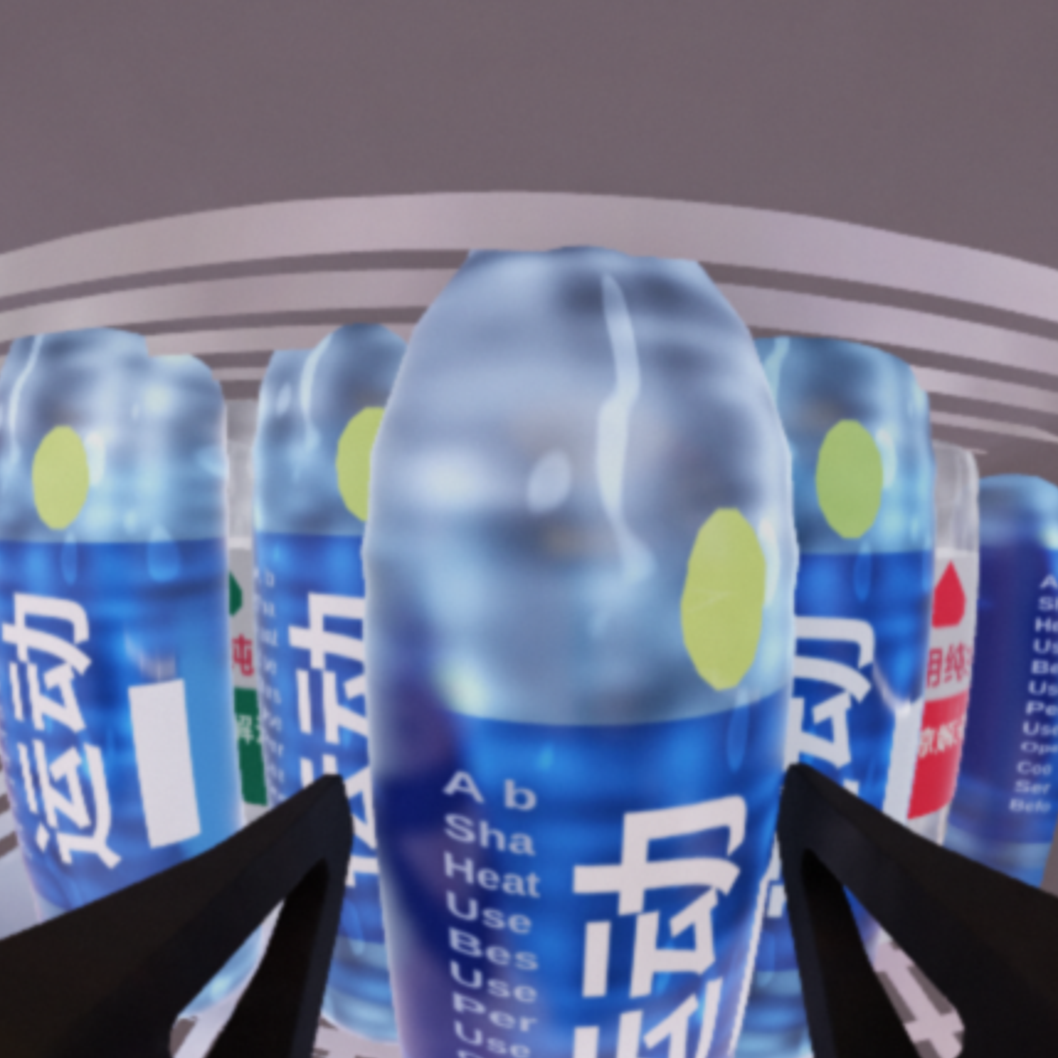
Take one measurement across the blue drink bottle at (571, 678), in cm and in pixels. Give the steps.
Physical span ~ 5.9 cm
Opposite edges: (364, 678), (791, 678)
Span in pixels = 791 - 364 = 427 px
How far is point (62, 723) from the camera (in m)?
0.12
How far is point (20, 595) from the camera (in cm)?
12.0
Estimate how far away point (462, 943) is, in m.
0.08
